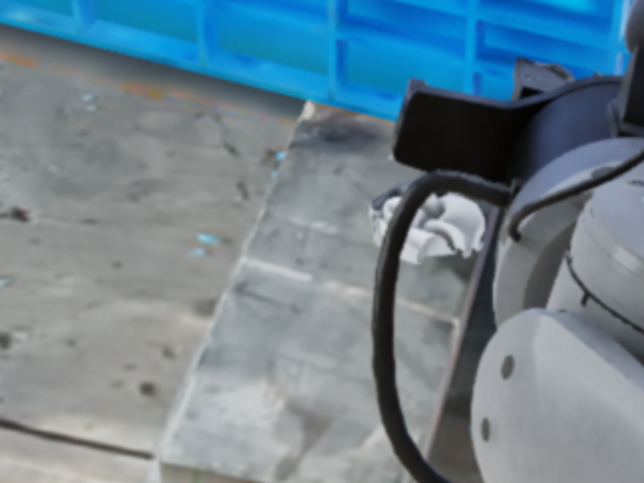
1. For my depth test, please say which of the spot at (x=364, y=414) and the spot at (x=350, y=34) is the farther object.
the spot at (x=350, y=34)
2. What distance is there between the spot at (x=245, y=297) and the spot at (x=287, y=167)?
85 millimeters
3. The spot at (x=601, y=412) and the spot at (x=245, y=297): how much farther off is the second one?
359 millimeters
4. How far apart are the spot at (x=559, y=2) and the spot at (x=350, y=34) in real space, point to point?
96 millimeters
